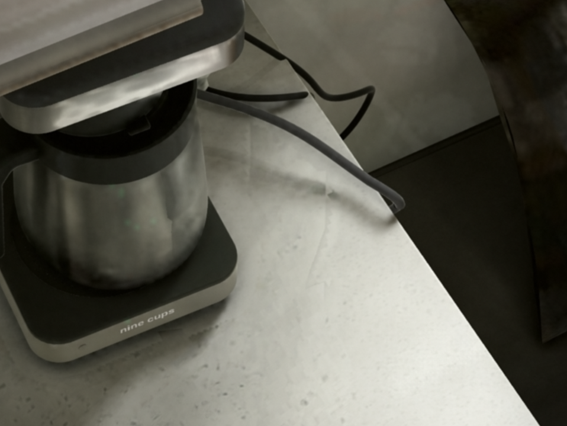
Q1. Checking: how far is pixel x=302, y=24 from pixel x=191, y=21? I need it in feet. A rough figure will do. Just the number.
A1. 2

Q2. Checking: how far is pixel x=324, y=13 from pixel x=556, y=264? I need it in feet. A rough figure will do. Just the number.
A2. 1

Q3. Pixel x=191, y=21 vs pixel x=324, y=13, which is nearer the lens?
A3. pixel x=191, y=21

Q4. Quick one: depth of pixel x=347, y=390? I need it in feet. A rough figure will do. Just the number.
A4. 5

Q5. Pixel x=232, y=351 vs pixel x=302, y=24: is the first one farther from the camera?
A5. No

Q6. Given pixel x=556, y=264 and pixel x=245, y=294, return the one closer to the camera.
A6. pixel x=245, y=294

